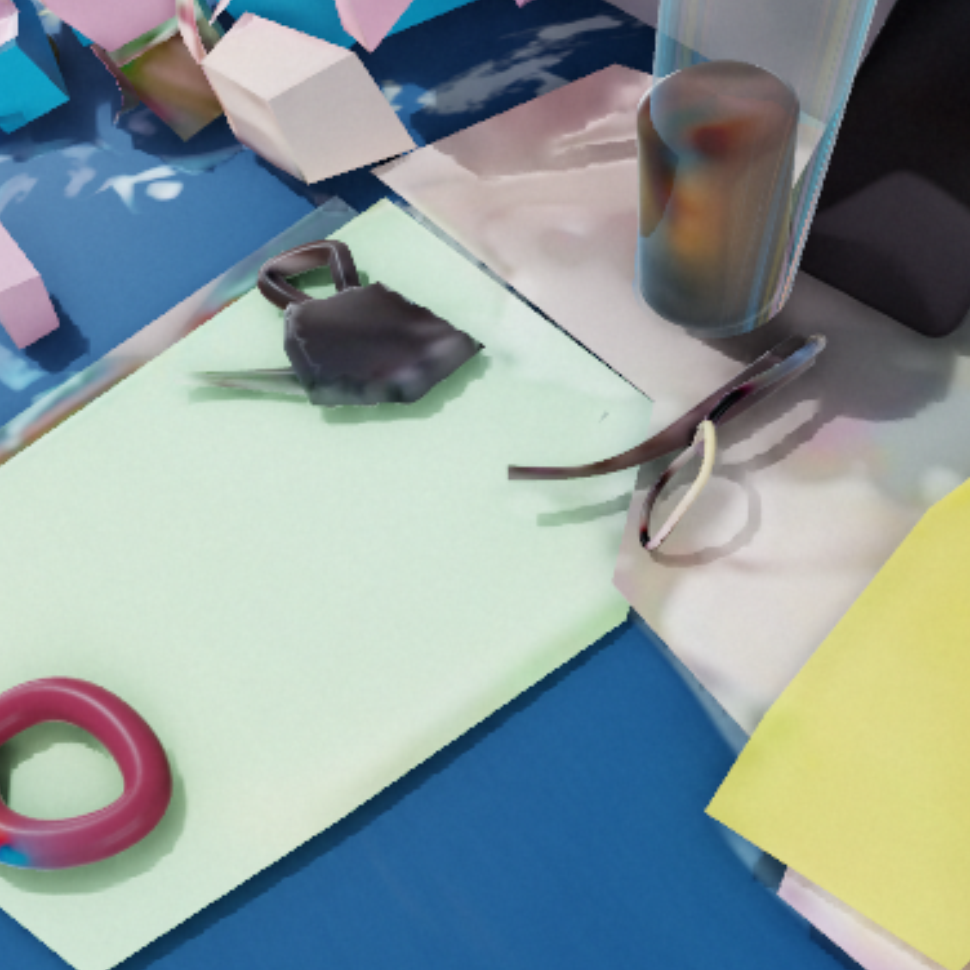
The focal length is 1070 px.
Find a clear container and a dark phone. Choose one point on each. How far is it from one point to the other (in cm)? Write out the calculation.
Clear container: pixel (715, 161), depth ~ 35.5 cm
Dark phone: pixel (968, 127), depth ~ 36.6 cm
Offset in the image plane ~ 9.1 cm
Depth offset = 36.6 - 35.5 = 1.1 cm
Total distance = sqrt(offset in the image plane**2 + depth offset**2) = sqrt(9.1**2 + 1.1**2) = 9.2 cm
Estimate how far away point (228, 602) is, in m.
0.40
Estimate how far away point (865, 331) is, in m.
0.41
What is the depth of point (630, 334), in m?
0.43
